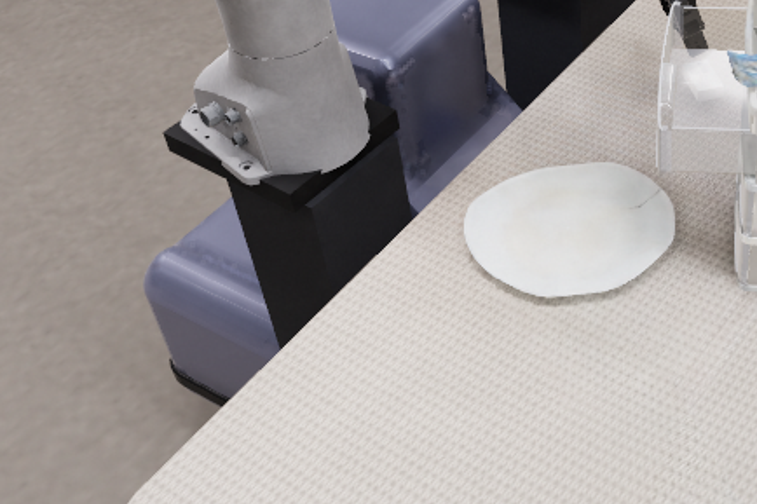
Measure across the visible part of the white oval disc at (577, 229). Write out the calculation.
Physical span ≈ 20.7 cm
Edges: (465, 241), (674, 220)
Apparent span = √((674 - 465)² + (241 - 220)²) = 210 px
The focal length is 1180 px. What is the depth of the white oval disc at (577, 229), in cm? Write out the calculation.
Distance = focal length × physical span / apparent span = 1180 × 20.7 / 210 = 116.3 cm
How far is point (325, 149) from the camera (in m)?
1.242
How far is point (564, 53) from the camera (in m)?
1.604
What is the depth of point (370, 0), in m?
1.480
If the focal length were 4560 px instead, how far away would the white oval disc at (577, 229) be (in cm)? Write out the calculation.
Distance = focal length × physical span / apparent span = 4560 × 20.7 / 210 = 449.5 cm
